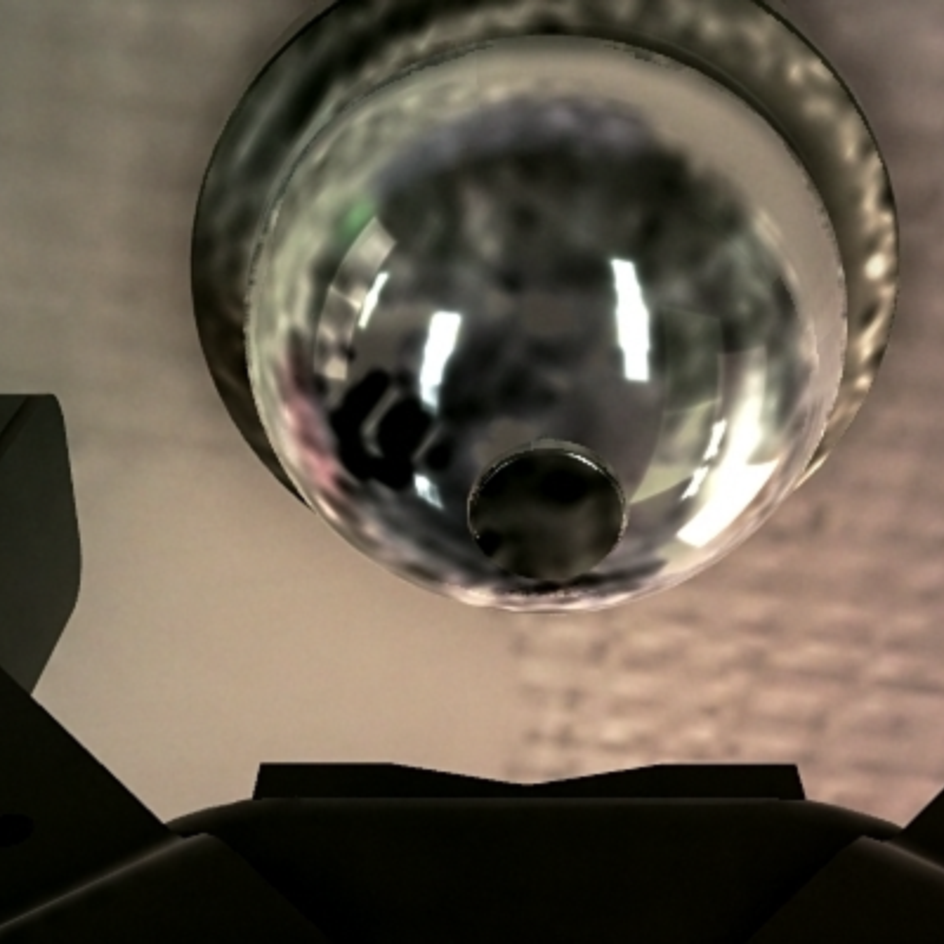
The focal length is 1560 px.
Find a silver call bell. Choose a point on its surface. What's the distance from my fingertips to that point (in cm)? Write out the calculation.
Where the fingertips would meet: pixel (517, 457), depth ≈ 15.4 cm
Silver call bell: pixel (454, 378), depth ≈ 15.5 cm
Forward = object depth - fingertip depth = 15.5 - 15.4 = 0.1 cm
Right of the fingertips ≈ -0.6 cm
Down from the fingertips ≈ -0.8 cm
Straight-line distance = sqrt(forward^2 + right^2 + down^2) = sqrt(0.1^2 + (-0.6)^2 + (-0.8)^2) = 1.0 cm
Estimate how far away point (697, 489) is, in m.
0.16
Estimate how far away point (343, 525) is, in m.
0.17
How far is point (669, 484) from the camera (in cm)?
16.1
